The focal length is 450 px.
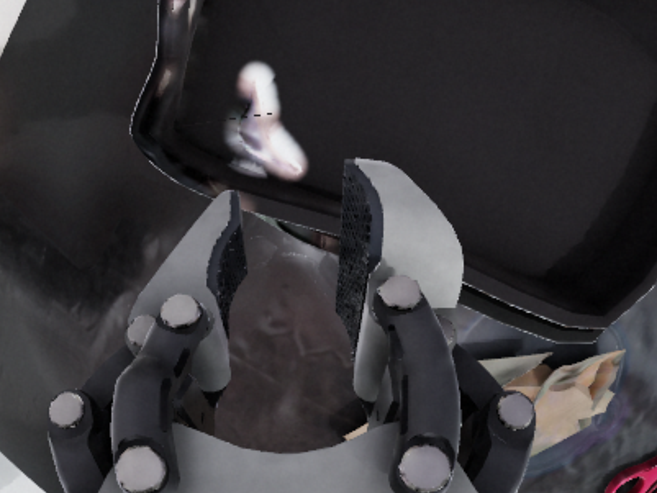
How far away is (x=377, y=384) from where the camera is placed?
0.340 feet

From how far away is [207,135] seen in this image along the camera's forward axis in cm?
21.7

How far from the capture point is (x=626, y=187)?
189 millimetres

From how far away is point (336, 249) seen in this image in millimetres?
227

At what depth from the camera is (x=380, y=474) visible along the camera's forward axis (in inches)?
2.62

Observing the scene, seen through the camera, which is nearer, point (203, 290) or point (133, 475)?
point (133, 475)

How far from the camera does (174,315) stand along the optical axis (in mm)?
83

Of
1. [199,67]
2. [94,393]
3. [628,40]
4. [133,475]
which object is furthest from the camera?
[199,67]

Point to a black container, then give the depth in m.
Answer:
[367,43], 0.181 m

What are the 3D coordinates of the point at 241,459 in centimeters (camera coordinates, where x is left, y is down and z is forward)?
(1.4, 3.5, 6.7)

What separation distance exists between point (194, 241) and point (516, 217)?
164mm

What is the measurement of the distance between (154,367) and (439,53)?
16.7 centimetres

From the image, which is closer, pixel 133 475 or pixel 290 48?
pixel 133 475

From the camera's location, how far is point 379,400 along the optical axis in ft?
0.292

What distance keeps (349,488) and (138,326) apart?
0.054 meters

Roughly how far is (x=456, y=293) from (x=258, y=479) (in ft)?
0.181

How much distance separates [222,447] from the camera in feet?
0.223

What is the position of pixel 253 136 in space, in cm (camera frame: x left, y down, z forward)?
(3.7, -5.4, 21.4)
